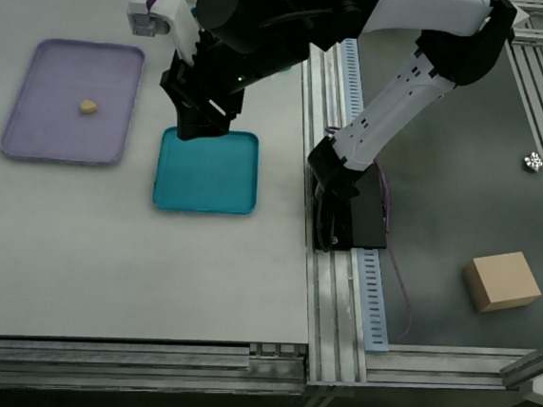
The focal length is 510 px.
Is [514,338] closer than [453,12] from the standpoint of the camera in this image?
No

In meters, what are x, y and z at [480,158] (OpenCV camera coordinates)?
(0.426, -0.092, 1.035)

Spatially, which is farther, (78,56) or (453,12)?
(78,56)

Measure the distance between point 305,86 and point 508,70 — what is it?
48.7 cm

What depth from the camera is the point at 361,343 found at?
815mm

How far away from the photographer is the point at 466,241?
929mm

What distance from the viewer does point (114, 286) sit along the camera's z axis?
83.1 cm

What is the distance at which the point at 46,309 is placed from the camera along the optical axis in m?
0.803

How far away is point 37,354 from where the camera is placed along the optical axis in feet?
2.559

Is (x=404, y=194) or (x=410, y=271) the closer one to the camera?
(x=410, y=271)

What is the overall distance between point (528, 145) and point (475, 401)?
3.344ft

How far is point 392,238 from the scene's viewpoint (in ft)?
3.014

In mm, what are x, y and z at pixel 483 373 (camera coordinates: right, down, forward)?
(342, 274, 814)

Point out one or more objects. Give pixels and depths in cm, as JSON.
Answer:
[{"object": "beige box", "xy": [488, 284], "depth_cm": 83.1}, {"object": "purple tray", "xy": [53, 132], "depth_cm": 97.6}, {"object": "teal tray", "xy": [217, 173], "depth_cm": 96.2}]

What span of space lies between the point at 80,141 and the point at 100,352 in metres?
0.396

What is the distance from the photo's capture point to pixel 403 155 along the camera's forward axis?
1021mm

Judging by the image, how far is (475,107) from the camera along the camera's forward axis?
3.637 feet

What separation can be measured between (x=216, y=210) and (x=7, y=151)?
0.396 m
